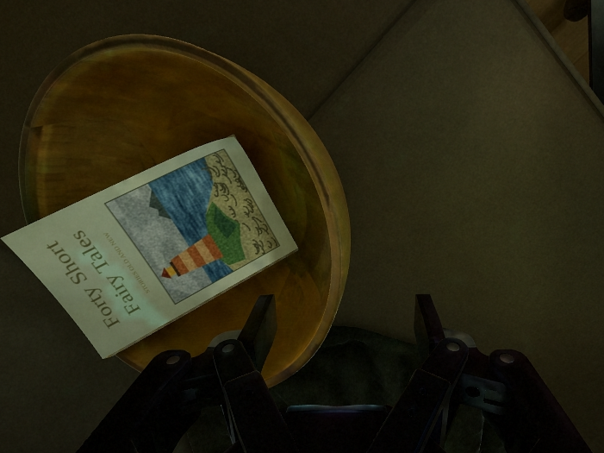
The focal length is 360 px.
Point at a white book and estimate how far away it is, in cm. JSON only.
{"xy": [85, 252], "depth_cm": 29.7}
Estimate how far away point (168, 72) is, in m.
0.282
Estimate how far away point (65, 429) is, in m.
0.391
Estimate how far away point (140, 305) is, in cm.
31.5
